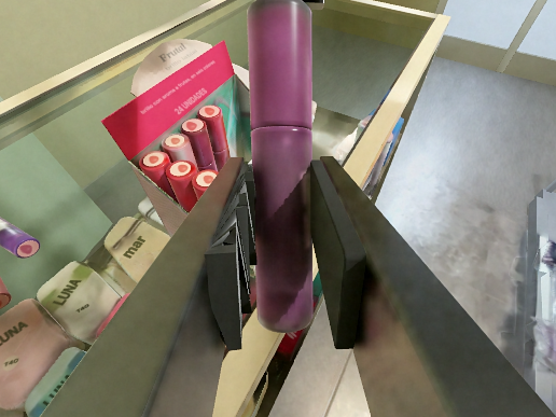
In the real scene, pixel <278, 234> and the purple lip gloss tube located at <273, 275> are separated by 1 cm, point to point.
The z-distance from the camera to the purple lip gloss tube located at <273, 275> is 8 cm.
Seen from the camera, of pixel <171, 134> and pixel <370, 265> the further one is pixel <171, 134>.
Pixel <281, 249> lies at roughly 8 cm from the camera.
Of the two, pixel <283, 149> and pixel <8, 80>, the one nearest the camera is pixel <283, 149>.
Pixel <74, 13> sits 113 cm from the camera.
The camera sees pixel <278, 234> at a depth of 8 cm.
